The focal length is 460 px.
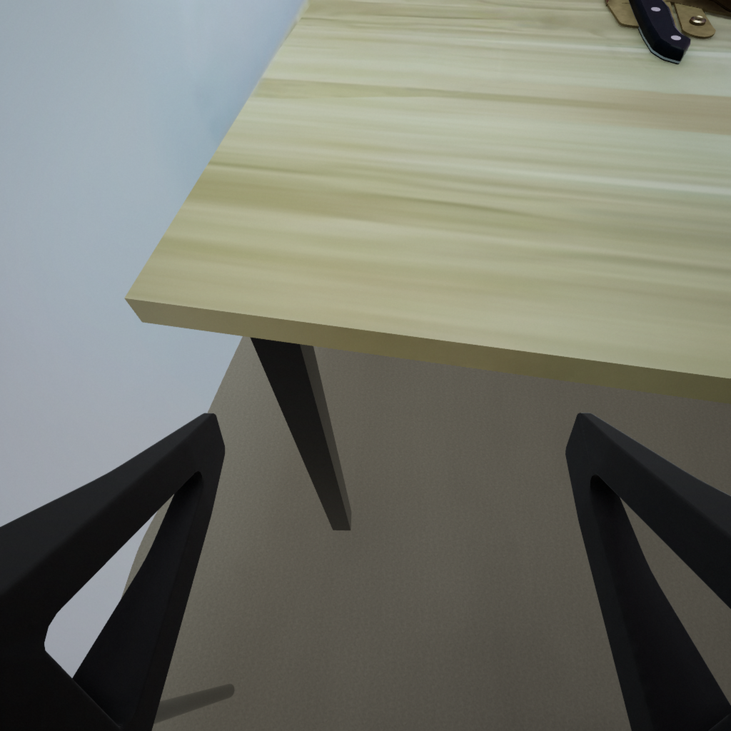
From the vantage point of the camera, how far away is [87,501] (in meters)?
0.076

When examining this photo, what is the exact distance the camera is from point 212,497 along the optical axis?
11.6 centimetres

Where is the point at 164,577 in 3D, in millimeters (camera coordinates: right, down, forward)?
(-43, 46, 99)

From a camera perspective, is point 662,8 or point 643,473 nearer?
point 643,473

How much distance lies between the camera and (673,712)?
0.081 m

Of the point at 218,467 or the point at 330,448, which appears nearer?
the point at 218,467

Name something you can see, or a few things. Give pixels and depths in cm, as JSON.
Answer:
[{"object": "cleaver", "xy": [658, 38], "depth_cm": 36.2}]

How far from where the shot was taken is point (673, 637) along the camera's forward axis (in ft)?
0.286

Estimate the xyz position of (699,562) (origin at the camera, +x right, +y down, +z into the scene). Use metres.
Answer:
(0.050, 0.029, 0.069)

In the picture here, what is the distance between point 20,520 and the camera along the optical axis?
0.071 metres

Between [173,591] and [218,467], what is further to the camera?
[218,467]

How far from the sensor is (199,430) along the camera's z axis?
0.107 metres

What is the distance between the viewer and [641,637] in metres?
0.087

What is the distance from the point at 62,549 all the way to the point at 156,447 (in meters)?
0.031

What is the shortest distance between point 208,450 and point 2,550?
5.1 centimetres

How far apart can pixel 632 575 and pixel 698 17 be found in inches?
19.69

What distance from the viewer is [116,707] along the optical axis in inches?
3.42
